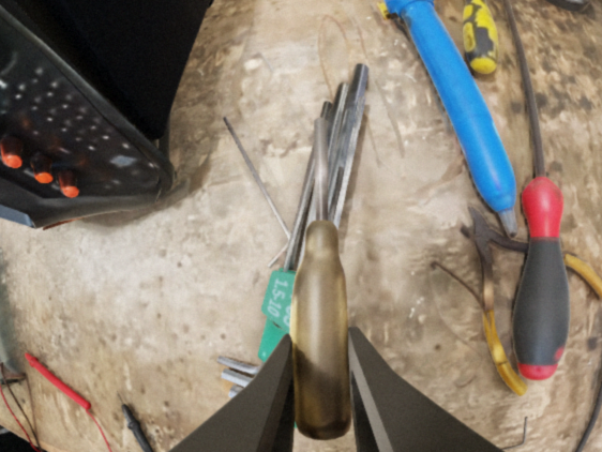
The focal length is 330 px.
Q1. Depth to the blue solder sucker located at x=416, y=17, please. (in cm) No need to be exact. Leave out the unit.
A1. 19

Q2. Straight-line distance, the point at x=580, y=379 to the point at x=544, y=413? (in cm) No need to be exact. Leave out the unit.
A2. 3

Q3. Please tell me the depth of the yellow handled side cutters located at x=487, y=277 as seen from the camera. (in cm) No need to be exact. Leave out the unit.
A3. 17

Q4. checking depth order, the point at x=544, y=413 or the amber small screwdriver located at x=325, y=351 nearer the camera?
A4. amber small screwdriver located at x=325, y=351

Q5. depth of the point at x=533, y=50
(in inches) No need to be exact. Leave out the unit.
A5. 7

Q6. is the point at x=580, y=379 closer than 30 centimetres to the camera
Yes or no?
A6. Yes.

